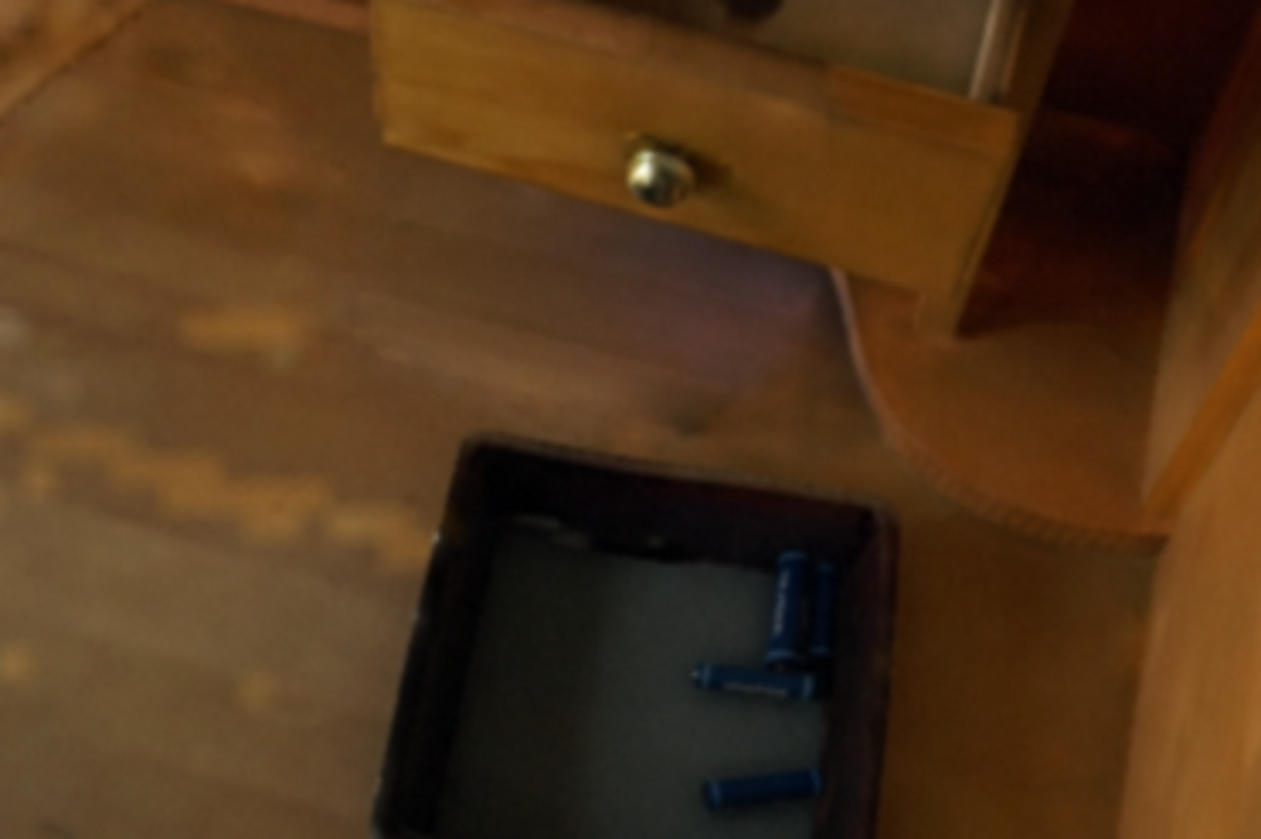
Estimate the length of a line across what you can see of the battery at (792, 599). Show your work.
True span ≈ 4.9 cm
Edges: (783, 671), (799, 550)
Span in pixels = √((799 − 783)² + (671 − 550)²) = 122 px
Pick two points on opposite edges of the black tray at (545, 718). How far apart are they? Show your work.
True span ≈ 17.2 cm
Edges: (408, 643), (886, 720)
Span in pixels = √((886 − 408)² + (720 − 643)²) = 484 px
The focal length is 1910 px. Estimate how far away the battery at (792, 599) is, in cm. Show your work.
Distance from the camera = focal length × true span / span in pixels = 1910 × 4.9 / 122 = 76.7 cm
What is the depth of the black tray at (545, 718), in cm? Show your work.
Distance from the camera = focal length × true span / span in pixels = 1910 × 17.2 / 484 = 67.9 cm
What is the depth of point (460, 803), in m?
0.706
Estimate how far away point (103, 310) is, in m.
0.816
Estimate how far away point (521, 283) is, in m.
0.834
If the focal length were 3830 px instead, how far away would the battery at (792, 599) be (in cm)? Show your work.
Distance from the camera = focal length × true span / span in pixels = 3830 × 4.9 / 122 = 153.8 cm
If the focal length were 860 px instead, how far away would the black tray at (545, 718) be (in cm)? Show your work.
Distance from the camera = focal length × true span / span in pixels = 860 × 17.2 / 484 = 30.6 cm
